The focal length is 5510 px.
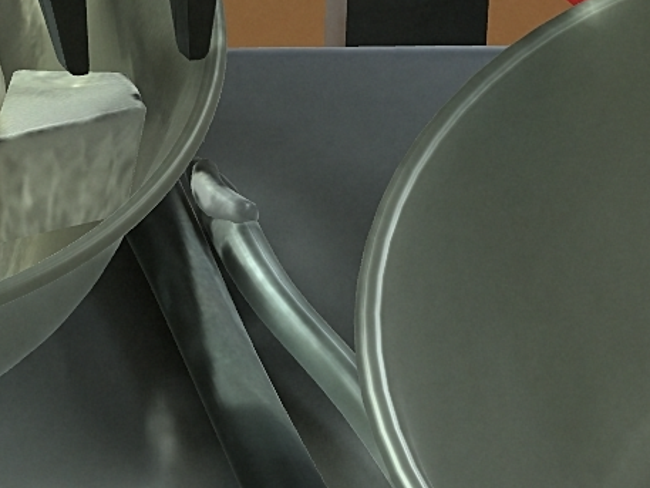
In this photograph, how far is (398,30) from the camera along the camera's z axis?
1.75m

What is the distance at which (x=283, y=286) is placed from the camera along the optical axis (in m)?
1.01

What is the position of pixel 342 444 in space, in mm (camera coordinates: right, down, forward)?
(3, 37, 1004)

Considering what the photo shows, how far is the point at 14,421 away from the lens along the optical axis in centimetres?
100.6

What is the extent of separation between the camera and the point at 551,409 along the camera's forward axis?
0.98 metres

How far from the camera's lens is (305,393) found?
1013 mm

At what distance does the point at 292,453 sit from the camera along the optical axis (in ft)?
3.23

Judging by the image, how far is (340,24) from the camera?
1776 mm

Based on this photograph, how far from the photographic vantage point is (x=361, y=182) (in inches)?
41.52

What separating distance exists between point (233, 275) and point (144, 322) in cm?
2.0

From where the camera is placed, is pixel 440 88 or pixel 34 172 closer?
pixel 34 172

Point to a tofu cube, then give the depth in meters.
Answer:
(40, 154), 0.972 meters

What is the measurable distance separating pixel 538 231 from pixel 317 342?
0.163ft

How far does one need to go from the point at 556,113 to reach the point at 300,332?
66mm

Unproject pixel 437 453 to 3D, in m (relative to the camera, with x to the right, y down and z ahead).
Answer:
(0.019, 0.036, 0.940)

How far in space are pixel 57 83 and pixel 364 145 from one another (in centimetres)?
9.3
